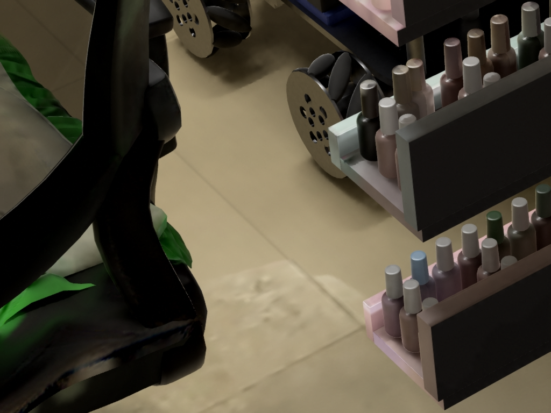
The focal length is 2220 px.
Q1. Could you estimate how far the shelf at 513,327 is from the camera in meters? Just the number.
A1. 1.93

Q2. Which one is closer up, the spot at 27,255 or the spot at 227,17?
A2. spot at 27,255

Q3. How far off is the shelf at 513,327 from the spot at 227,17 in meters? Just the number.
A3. 0.91

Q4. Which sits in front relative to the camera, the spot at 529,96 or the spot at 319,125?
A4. spot at 529,96

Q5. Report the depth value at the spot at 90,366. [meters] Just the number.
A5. 1.83

